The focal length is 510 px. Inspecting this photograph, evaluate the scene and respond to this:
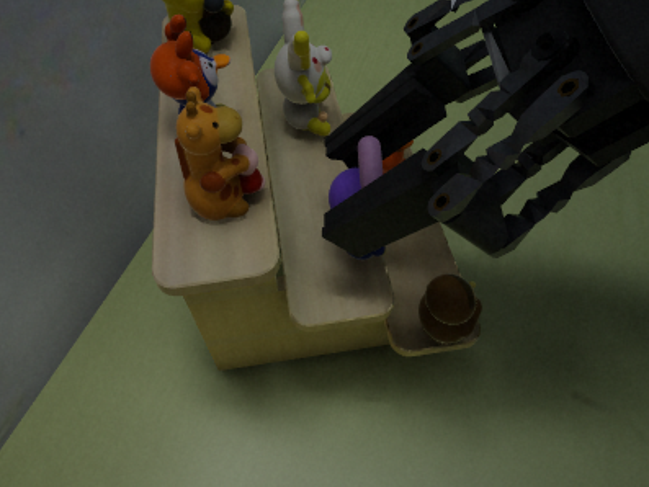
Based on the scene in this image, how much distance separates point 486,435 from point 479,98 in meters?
0.303

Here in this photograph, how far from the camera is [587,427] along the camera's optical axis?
12.28 inches

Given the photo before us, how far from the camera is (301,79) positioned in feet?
0.906

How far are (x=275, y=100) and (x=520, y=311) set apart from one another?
0.217 metres

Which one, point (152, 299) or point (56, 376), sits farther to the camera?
point (152, 299)

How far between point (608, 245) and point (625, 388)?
107 mm

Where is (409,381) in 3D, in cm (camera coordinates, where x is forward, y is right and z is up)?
(32.8, 5.2, -8.6)

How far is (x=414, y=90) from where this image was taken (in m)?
0.211

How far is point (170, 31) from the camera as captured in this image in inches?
8.61

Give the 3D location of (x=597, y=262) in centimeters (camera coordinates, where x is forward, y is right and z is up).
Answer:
(37.6, 19.3, -1.3)

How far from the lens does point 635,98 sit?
0.138 metres

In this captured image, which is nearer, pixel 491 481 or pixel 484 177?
pixel 484 177

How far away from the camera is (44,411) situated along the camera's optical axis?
1.046ft

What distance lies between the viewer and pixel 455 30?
19.6 cm

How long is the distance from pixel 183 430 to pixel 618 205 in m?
0.354

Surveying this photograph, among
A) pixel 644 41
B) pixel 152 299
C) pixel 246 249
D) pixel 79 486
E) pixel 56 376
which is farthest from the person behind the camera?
pixel 152 299

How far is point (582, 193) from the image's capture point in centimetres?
41.2
